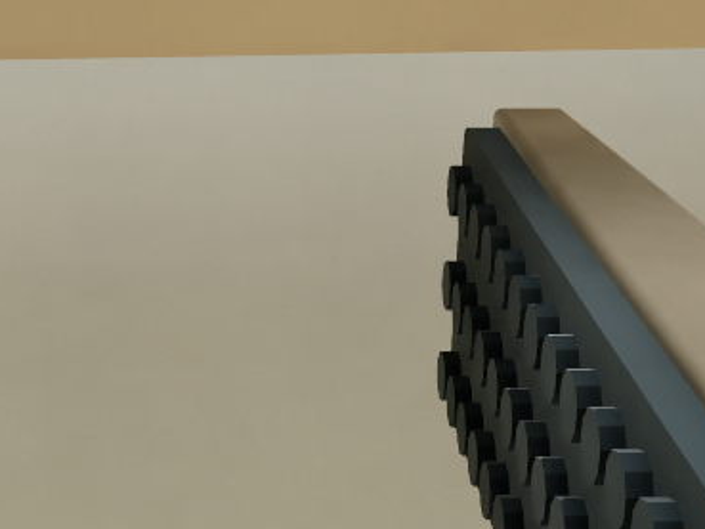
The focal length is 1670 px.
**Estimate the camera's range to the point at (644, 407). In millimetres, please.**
Looks like 63 mm.

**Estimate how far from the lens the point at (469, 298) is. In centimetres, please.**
9.8 cm, roughly.

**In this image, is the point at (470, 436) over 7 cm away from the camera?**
Yes.

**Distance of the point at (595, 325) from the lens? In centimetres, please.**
Close to 7.1 cm.

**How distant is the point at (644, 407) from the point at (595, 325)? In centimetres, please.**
0.8 cm

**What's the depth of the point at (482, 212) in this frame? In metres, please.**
The camera is 0.093 m from the point at (482, 212).

